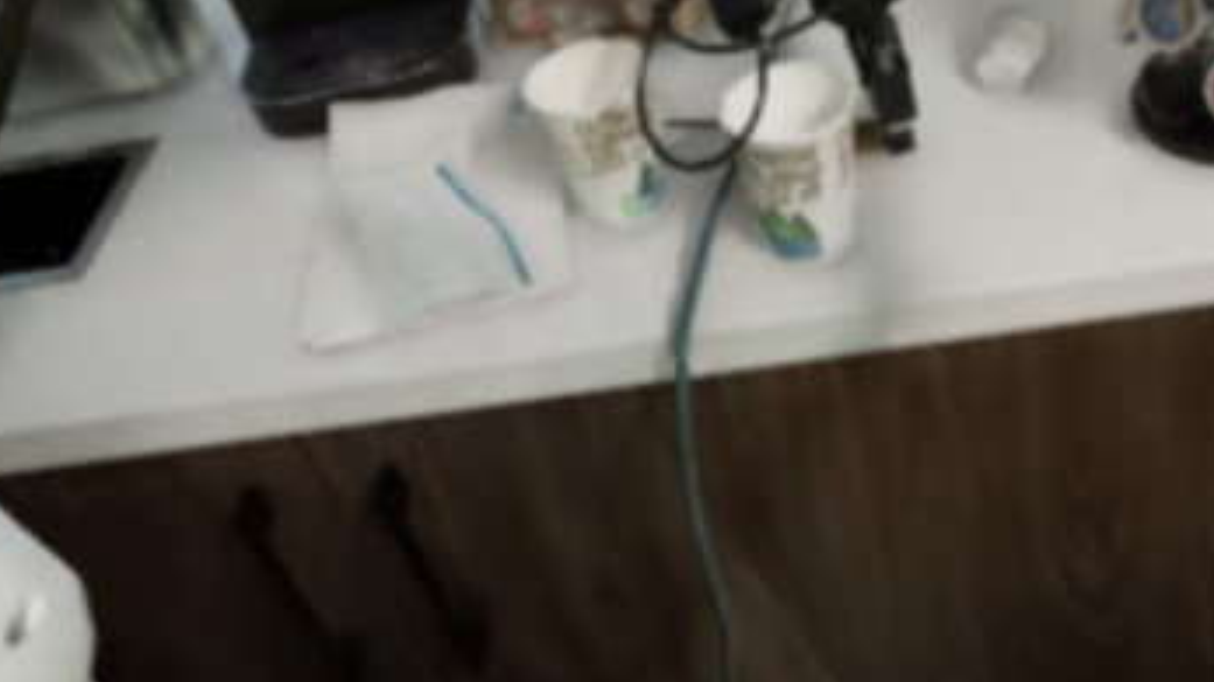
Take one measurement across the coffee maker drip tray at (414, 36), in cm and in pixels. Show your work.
True size ~ 19.8 cm
Edges: (238, 79), (468, 26)
Size in pixels = sqrt((468 - 238)**2 + (79 - 26)**2) = 236 px
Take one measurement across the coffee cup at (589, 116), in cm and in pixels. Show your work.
True size ~ 13.4 cm
Edges: (577, 42), (608, 230)
Size in pixels = sqrt((608 - 577)**2 + (230 - 42)**2) = 191 px
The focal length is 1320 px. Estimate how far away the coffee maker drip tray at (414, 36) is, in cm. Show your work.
Distance from the camera = focal length * true size / size in pixels = 1320 * 19.8 / 236 = 110.7 cm
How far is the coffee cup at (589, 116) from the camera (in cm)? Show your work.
Distance from the camera = focal length * true size / size in pixels = 1320 * 13.4 / 191 = 92.6 cm
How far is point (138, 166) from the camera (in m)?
1.111
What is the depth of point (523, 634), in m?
1.074
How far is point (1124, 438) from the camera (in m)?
0.945
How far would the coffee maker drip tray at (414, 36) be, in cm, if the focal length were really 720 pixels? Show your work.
Distance from the camera = focal length * true size / size in pixels = 720 * 19.8 / 236 = 60.4 cm
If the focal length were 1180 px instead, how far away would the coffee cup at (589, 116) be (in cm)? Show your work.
Distance from the camera = focal length * true size / size in pixels = 1180 * 13.4 / 191 = 82.8 cm
